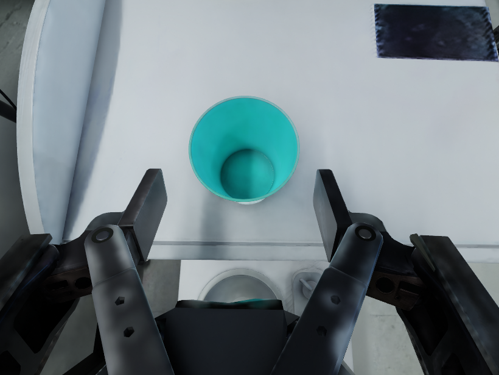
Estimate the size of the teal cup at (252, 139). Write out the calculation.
Physical size ≈ 4.9 cm
Opposite edges: (205, 187), (282, 110)
Size in pixels = √((282 - 205)² + (187 - 110)²) = 109 px
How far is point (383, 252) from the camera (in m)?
0.099
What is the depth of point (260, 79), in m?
0.213
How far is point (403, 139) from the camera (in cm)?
19.9
